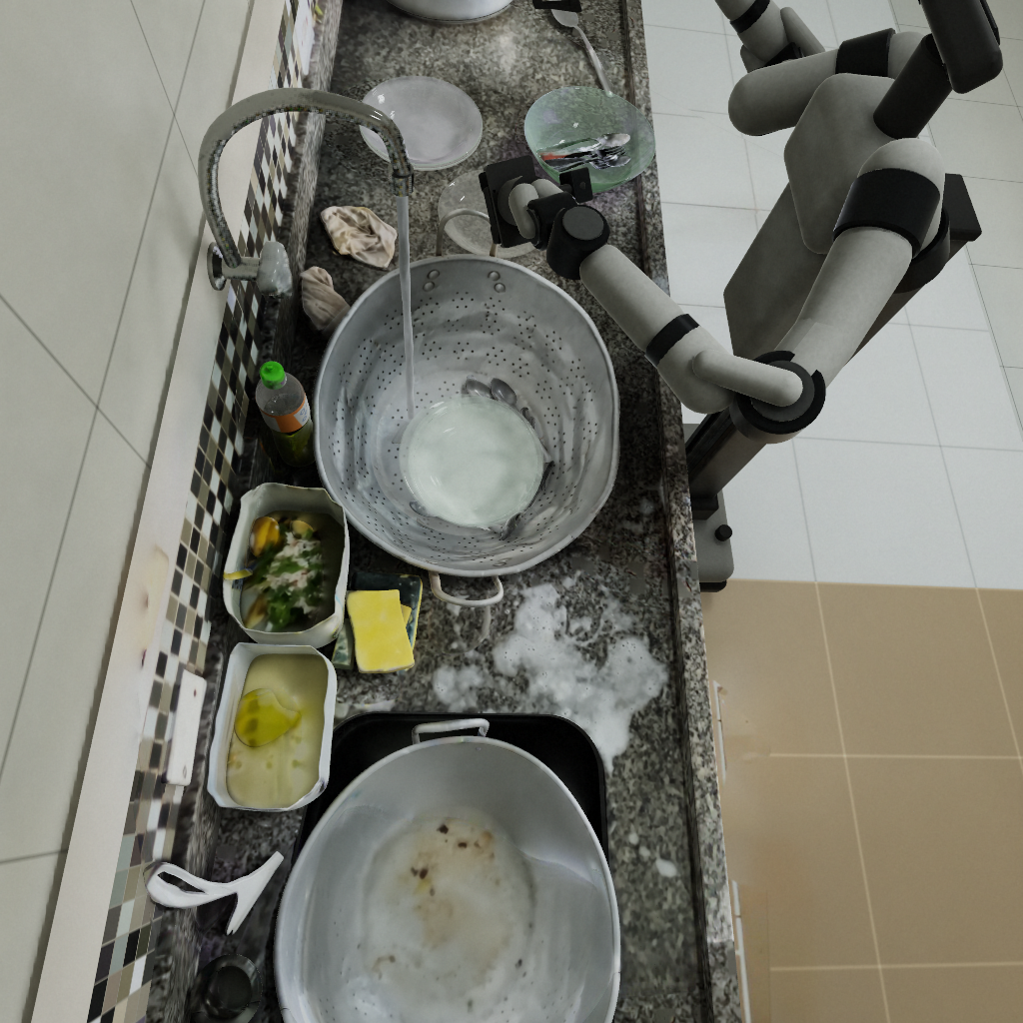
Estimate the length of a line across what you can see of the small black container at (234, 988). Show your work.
Real span ≈ 7.3 cm
Edge pixels: (191, 988), (261, 988)
Apparent span = 261 − 191 = 70 px
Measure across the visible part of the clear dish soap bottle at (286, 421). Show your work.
Real span ≈ 5.5 cm
Edge pixels: (269, 427), (309, 414)
Apparent span = √((309 − 269)² + (427 − 414)²) = 42 px
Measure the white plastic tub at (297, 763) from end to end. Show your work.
Real span ≈ 19.4 cm
Edge pixels: (265, 810), (279, 645)
Apparent span = √((279 − 265)² + (810 − 645)²) = 166 px
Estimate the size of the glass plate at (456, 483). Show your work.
Real span ≈ 22.3 cm
Edge pixels: (398, 459), (537, 459)
Apparent span = 537 − 398 = 139 px
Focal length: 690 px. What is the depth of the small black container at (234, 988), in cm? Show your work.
Distance from the camera = focal length × real span ÷ apparent span = 690 × 7.3 ÷ 70 = 72.0 cm
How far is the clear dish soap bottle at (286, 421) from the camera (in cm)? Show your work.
Distance from the camera = focal length × real span ÷ apparent span = 690 × 5.5 ÷ 42 = 90.4 cm
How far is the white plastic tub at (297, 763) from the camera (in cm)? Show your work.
Distance from the camera = focal length × real span ÷ apparent span = 690 × 19.4 ÷ 166 = 80.6 cm
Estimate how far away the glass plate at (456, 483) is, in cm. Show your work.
Distance from the camera = focal length × real span ÷ apparent span = 690 × 22.3 ÷ 139 = 110.7 cm
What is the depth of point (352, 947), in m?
0.95
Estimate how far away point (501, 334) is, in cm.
116.9
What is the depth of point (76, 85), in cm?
50.1
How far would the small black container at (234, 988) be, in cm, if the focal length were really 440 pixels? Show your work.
Distance from the camera = focal length × real span ÷ apparent span = 440 × 7.3 ÷ 70 = 45.9 cm
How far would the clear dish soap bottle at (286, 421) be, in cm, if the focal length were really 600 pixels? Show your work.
Distance from the camera = focal length × real span ÷ apparent span = 600 × 5.5 ÷ 42 = 78.6 cm
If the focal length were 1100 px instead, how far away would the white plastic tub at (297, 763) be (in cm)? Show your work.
Distance from the camera = focal length × real span ÷ apparent span = 1100 × 19.4 ÷ 166 = 128.6 cm
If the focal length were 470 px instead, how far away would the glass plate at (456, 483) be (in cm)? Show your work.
Distance from the camera = focal length × real span ÷ apparent span = 470 × 22.3 ÷ 139 = 75.4 cm
